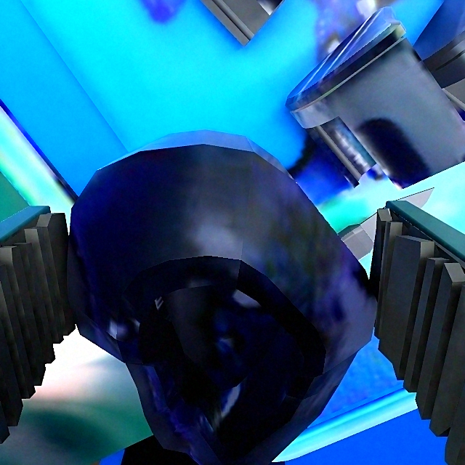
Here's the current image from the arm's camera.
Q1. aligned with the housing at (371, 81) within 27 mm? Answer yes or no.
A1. No

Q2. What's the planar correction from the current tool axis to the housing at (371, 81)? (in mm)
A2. 53 mm to the right and 35 mm up

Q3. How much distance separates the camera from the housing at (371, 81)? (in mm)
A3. About 136 mm

